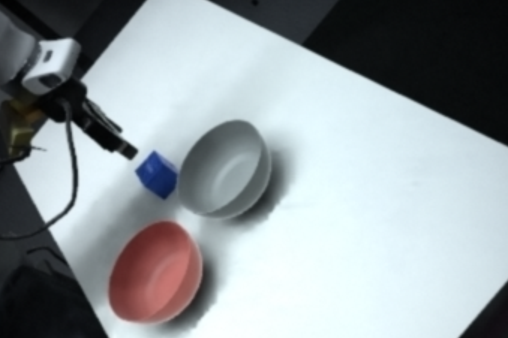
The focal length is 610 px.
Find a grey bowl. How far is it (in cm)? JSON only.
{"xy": [233, 160], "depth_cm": 105.1}
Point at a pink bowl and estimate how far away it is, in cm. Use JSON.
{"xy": [161, 262], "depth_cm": 103.8}
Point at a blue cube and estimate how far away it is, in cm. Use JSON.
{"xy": [156, 178], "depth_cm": 109.2}
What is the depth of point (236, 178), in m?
1.032
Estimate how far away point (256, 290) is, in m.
0.900
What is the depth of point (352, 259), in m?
0.828
